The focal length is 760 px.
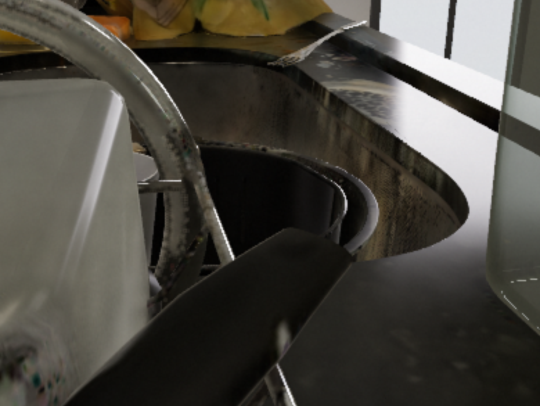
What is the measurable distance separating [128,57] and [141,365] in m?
0.110

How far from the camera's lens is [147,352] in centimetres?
12.5

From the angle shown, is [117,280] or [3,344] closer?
[3,344]

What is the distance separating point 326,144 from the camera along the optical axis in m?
0.695

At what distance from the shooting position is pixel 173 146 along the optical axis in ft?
0.713

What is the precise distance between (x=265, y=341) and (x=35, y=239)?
0.042 meters

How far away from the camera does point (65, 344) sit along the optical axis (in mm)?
117

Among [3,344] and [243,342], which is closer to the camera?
[3,344]

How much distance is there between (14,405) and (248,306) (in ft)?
0.145

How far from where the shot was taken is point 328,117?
26.96 inches

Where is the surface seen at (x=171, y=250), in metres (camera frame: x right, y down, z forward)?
(-0.030, 0.014, 0.230)

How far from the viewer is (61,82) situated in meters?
0.186

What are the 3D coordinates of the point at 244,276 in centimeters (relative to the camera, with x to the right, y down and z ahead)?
(-0.5, 1.4, 14.5)

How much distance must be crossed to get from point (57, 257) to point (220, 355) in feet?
0.103

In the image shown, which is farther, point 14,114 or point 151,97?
point 151,97

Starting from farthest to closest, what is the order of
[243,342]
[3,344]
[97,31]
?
[97,31], [243,342], [3,344]

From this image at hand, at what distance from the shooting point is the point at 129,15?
3.359 feet

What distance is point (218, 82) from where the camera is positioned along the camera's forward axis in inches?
34.38

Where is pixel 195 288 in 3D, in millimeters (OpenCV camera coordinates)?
(-14, 16, 141)

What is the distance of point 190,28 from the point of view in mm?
949

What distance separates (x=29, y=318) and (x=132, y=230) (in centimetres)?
7.1

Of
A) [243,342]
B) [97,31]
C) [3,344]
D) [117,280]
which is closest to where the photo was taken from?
[3,344]

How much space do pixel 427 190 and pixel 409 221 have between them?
3.6 centimetres
